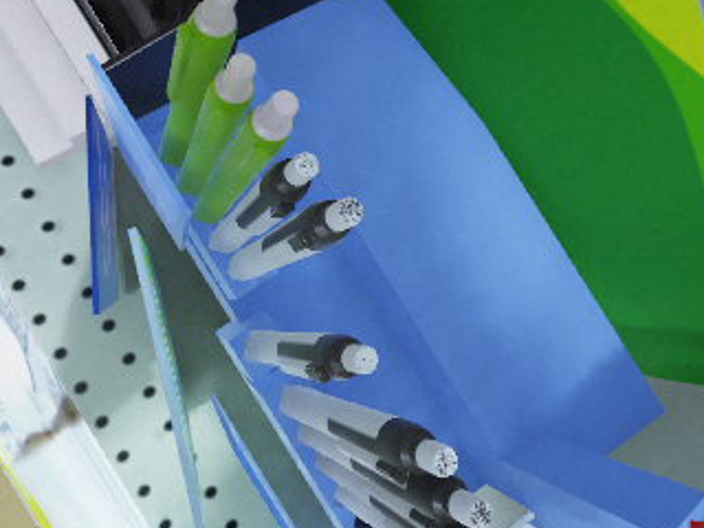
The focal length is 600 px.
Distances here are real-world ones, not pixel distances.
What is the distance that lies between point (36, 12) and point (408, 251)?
197 mm

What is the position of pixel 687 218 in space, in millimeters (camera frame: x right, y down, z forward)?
(116, -16, 204)

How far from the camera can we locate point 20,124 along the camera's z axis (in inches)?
10.50

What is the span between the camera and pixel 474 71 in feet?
0.765

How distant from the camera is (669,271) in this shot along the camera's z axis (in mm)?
232

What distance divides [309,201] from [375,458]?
0.143 m

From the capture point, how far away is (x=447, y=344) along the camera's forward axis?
0.244m

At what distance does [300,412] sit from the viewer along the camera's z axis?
21.1 centimetres

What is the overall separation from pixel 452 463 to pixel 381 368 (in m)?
0.147

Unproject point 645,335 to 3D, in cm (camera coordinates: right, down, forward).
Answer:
(13.4, 3.0, 27.7)

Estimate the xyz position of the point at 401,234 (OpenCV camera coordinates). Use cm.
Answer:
(2.0, -1.3, 24.1)

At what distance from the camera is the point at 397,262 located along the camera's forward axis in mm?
240

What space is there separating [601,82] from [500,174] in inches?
2.85

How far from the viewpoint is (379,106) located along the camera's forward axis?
0.791 feet

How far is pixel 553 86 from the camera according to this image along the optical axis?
206 millimetres

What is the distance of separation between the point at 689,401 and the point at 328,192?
0.591 ft

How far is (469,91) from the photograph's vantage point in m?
0.245
